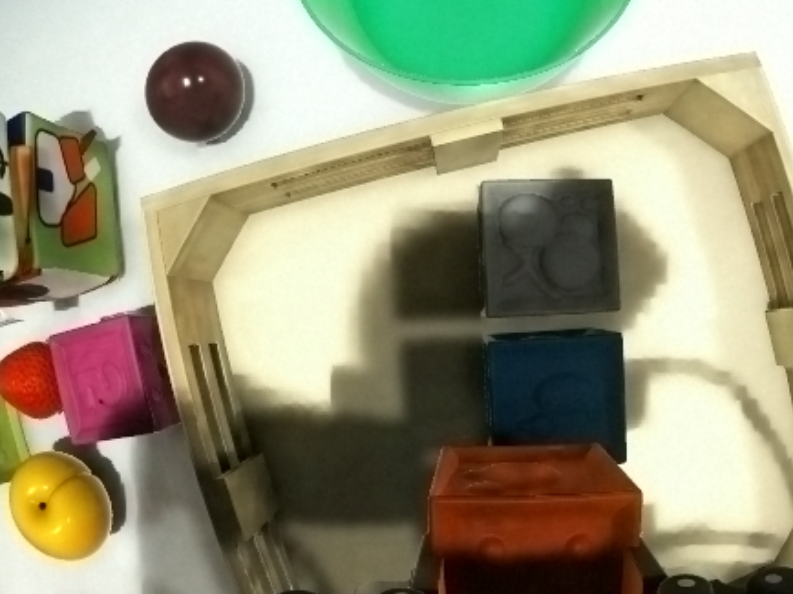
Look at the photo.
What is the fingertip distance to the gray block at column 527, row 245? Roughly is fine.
12 centimeters
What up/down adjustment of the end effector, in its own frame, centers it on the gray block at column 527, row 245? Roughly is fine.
10 centimeters up
